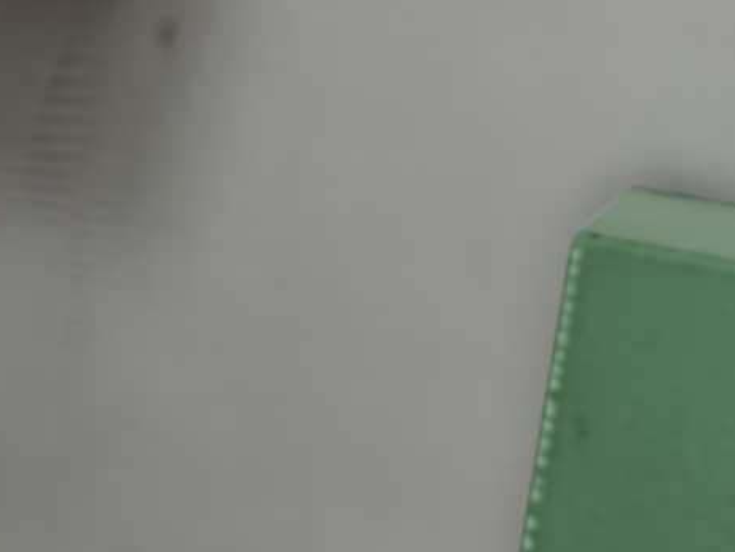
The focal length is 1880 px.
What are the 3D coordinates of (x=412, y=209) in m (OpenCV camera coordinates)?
(0.007, -0.010, 0.280)

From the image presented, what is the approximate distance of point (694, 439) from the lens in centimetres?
22.6

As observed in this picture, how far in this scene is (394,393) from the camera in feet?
0.94

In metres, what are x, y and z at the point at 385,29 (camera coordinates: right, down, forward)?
(0.003, -0.036, 0.276)

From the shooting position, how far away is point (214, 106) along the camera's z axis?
11.23 inches

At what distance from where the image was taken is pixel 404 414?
0.937ft

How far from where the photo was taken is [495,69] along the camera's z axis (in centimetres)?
27.3

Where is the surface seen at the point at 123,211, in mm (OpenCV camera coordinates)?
(-38, -10, 292)

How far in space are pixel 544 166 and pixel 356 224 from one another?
3.0 centimetres

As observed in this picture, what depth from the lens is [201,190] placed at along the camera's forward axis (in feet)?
0.95

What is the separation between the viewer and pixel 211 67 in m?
0.28

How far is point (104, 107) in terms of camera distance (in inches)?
11.42

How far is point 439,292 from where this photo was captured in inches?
11.05
